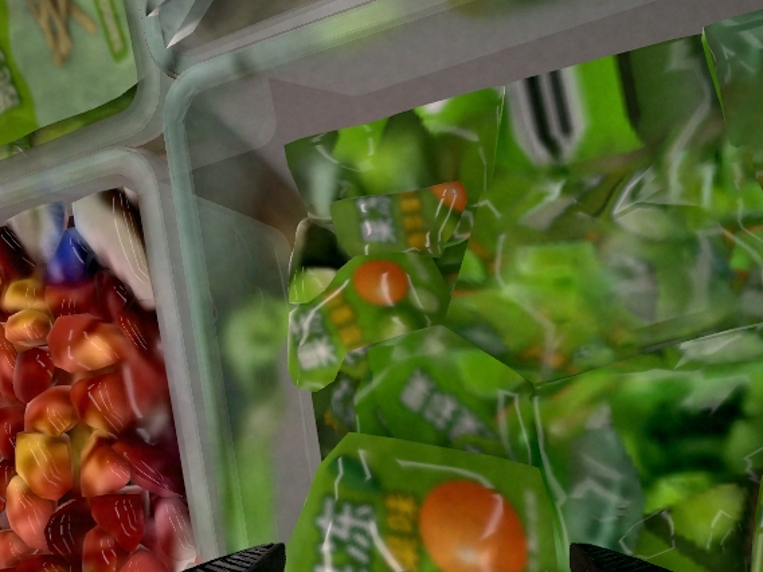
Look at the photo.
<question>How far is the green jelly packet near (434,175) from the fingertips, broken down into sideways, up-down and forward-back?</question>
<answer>To get to the green jelly packet near (434,175): 0.3 centimetres to the right, 13.7 centimetres up and 3.7 centimetres forward.</answer>
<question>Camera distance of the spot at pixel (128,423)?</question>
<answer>The depth is 22.6 centimetres.</answer>
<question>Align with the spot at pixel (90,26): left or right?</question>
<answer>Left, no doubt.</answer>
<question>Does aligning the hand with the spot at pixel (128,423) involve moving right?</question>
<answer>no</answer>
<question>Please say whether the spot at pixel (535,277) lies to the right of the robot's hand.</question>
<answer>yes</answer>
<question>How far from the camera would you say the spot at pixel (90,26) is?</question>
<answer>Close to 23.9 centimetres.</answer>
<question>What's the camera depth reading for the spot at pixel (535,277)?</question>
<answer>Roughly 21.6 centimetres.</answer>
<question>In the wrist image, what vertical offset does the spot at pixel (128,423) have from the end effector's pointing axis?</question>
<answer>Jog 2.9 centimetres up.</answer>
